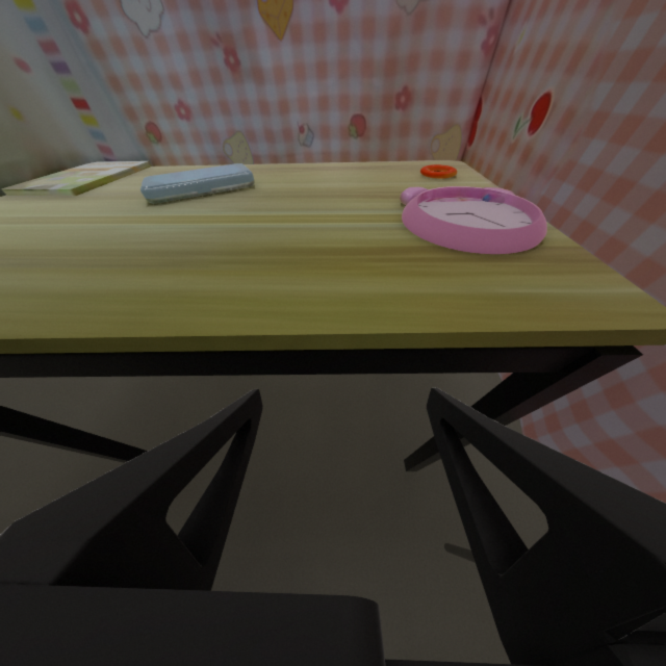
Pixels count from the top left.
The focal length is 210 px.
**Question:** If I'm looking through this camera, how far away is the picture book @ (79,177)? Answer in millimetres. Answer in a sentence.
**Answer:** The camera sees the picture book @ (79,177) at a depth of 491 mm.

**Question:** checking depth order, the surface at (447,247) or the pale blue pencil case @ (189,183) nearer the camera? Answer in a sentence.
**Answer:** Checking the surface at (447,247) against the pale blue pencil case @ (189,183), the one with less depth is the surface at (447,247).

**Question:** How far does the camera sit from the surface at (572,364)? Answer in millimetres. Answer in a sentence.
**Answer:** Relative to the camera, the surface at (572,364) sits at a depth of 205 mm.

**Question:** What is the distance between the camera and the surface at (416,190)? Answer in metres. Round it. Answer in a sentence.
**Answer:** The surface at (416,190) has a depth from the camera of 0.34 m.

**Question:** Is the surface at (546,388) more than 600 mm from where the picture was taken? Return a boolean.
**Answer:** false

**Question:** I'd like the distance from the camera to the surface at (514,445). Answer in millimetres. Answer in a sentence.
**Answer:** The camera is separated from the surface at (514,445) by 60 mm.

